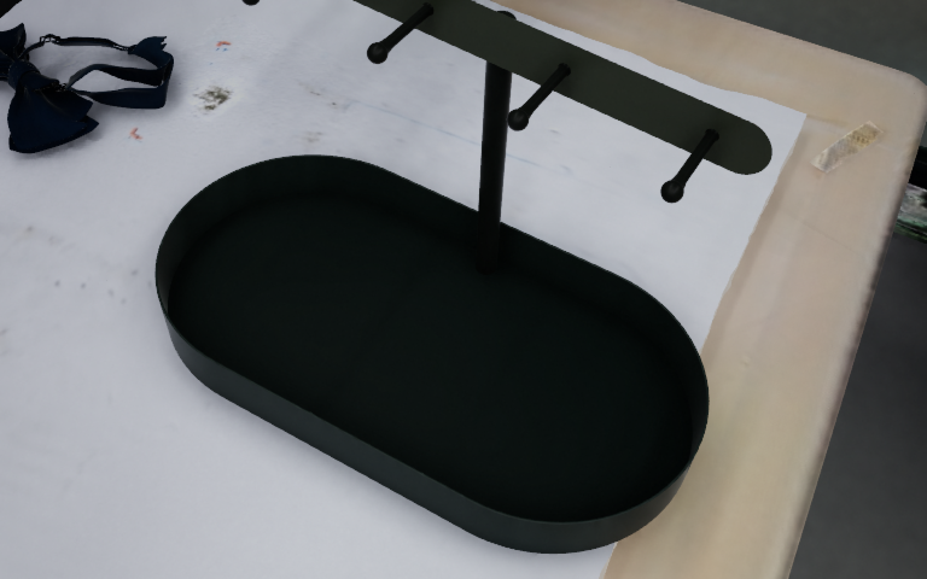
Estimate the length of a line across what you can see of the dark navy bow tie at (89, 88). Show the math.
Physical size ≈ 9.2 cm
Opposite edges: (12, 88), (167, 88)
Size in the image = 167 − 12 = 155 px
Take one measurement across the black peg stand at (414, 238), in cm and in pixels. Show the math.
Physical size ≈ 27.3 cm
Opposite edges: (251, 164), (704, 370)
Size in the image = √((704 − 251)² + (370 − 164)²) = 498 px
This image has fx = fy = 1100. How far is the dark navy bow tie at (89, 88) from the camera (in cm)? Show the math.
Depth = focal length × physical size ÷ size in the image = 1100 × 9.2 ÷ 155 = 65.3 cm
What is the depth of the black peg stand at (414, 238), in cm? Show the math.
Depth = focal length × physical size ÷ size in the image = 1100 × 27.3 ÷ 498 = 60.3 cm
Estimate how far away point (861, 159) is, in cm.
71.4
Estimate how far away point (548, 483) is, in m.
0.53
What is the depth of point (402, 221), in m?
0.63
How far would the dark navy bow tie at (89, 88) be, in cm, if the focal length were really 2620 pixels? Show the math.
Depth = focal length × physical size ÷ size in the image = 2620 × 9.2 ÷ 155 = 155.5 cm
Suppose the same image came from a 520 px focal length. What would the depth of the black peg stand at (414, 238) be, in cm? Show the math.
Depth = focal length × physical size ÷ size in the image = 520 × 27.3 ÷ 498 = 28.5 cm
